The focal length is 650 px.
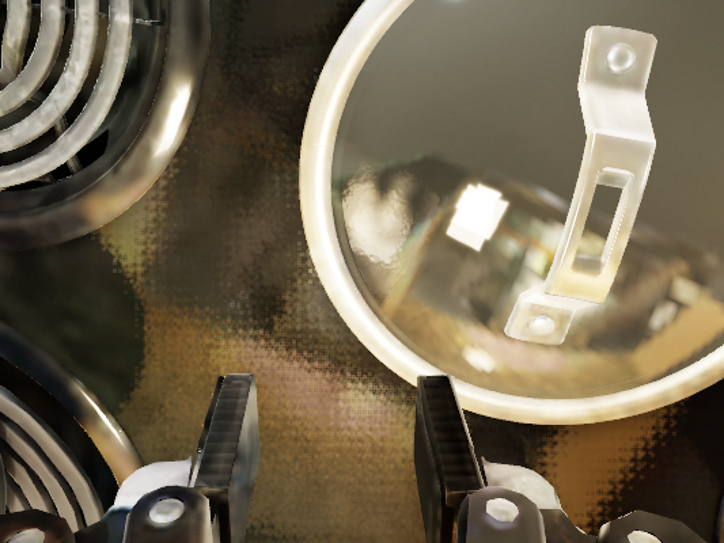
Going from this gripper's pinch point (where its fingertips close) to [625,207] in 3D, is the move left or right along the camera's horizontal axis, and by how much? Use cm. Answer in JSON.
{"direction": "right", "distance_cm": 7.6}

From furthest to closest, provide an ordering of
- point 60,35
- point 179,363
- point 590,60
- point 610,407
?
point 179,363, point 610,407, point 60,35, point 590,60

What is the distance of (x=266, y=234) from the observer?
23.8cm

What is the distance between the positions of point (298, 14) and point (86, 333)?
15.1 cm

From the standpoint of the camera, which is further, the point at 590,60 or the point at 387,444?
the point at 387,444

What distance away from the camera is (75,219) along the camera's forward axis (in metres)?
0.240

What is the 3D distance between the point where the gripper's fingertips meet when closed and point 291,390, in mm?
123

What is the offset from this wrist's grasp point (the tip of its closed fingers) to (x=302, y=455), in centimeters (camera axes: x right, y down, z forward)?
(-1.9, 4.7, 13.0)

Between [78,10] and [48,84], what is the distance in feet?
0.238

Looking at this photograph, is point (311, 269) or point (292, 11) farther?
point (311, 269)

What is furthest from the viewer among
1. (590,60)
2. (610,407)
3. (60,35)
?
(610,407)

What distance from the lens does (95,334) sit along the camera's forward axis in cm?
26.1

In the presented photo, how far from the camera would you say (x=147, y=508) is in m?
0.092

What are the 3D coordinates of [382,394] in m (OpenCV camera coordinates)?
(0.008, 0.049, 0.256)

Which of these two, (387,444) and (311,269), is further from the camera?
(387,444)

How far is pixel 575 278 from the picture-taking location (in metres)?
0.184

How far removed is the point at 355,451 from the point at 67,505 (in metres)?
0.130

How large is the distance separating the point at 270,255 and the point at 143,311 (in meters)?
0.059

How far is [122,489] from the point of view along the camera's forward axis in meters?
0.105

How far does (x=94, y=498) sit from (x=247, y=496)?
18.9 cm

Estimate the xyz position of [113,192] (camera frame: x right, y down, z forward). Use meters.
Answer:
(-0.092, -0.029, 0.235)

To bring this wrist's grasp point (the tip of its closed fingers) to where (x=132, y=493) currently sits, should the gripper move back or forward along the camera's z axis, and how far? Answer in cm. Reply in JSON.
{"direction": "back", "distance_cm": 3.6}

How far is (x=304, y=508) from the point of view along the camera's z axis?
280 millimetres

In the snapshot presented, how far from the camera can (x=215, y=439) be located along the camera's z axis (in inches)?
4.40

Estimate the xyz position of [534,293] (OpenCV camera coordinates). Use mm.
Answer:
(52, 7, 197)

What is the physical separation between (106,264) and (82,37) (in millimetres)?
85

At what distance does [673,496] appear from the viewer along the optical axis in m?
0.259
